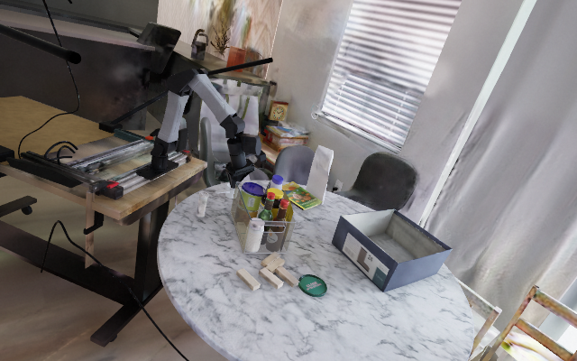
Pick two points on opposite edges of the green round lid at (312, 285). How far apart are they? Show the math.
Actual size ≈ 8.6 cm
Edge pixels: (299, 279), (326, 292)
Size in the image = √((326 - 299)² + (292 - 279)²) = 30 px
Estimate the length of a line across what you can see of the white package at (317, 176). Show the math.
Actual size ≈ 22.6 cm
Edge pixels: (314, 196), (324, 147)
Size in the image = √((324 - 314)² + (196 - 147)²) = 50 px
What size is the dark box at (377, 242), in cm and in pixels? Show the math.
Actual size ≈ 36.3 cm
Edge pixels: (339, 216), (427, 277)
Size in the image = √((427 - 339)² + (277 - 216)²) = 107 px
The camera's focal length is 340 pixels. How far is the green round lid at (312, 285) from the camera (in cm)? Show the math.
Depth = focal length × actual size / size in the image = 340 × 8.6 / 30 = 97.5 cm
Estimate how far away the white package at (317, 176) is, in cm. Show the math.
Depth = focal length × actual size / size in the image = 340 × 22.6 / 50 = 153.7 cm
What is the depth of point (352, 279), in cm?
106.0
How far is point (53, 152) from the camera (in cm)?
137.4
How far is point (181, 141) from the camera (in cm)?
155.8
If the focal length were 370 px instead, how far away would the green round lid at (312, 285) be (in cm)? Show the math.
Depth = focal length × actual size / size in the image = 370 × 8.6 / 30 = 106.1 cm
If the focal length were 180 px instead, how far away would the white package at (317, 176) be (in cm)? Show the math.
Depth = focal length × actual size / size in the image = 180 × 22.6 / 50 = 81.4 cm
